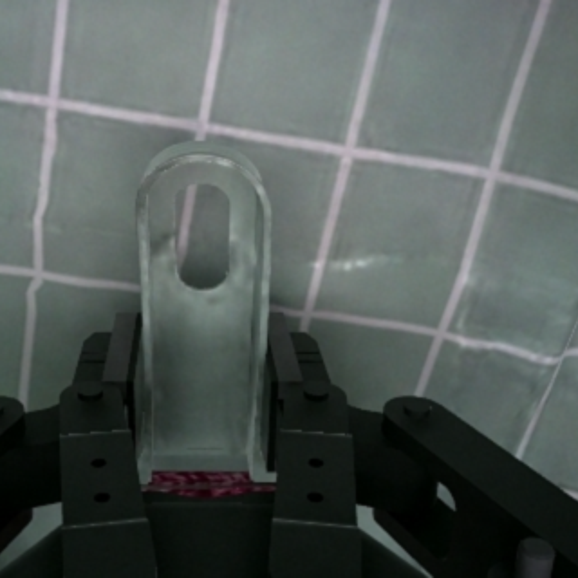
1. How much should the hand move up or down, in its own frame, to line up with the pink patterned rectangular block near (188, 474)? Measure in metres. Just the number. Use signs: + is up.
-0.043
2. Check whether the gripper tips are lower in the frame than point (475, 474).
no
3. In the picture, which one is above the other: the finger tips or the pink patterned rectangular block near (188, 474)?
the finger tips
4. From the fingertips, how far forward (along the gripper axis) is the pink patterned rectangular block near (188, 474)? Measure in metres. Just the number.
0.015
